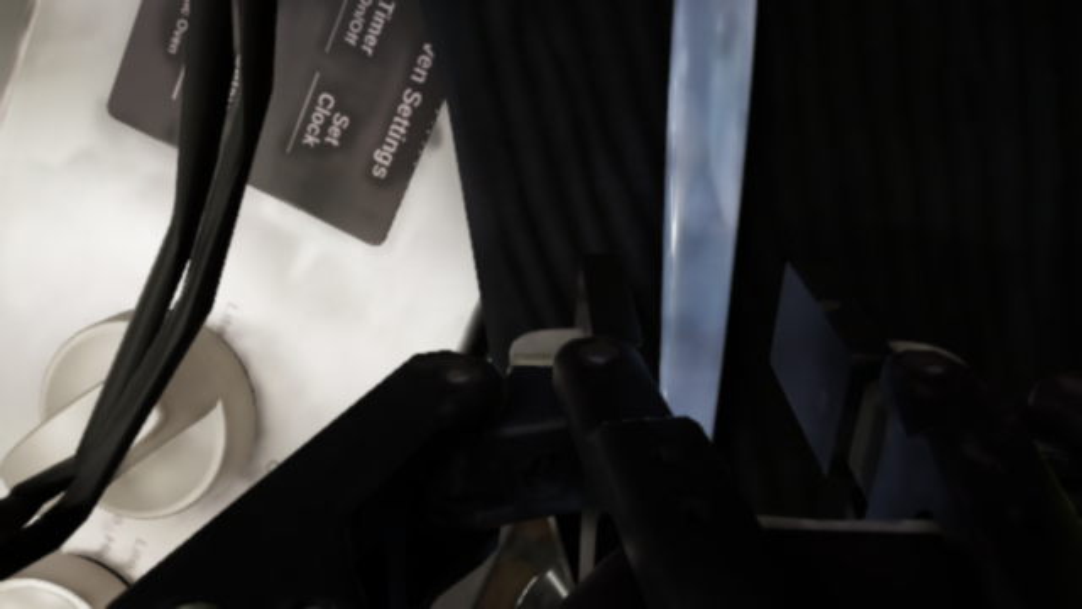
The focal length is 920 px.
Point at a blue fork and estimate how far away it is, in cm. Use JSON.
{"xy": [717, 70], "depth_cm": 17.4}
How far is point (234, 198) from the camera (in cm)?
11.2
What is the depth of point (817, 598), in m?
0.084
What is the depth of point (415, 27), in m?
0.207
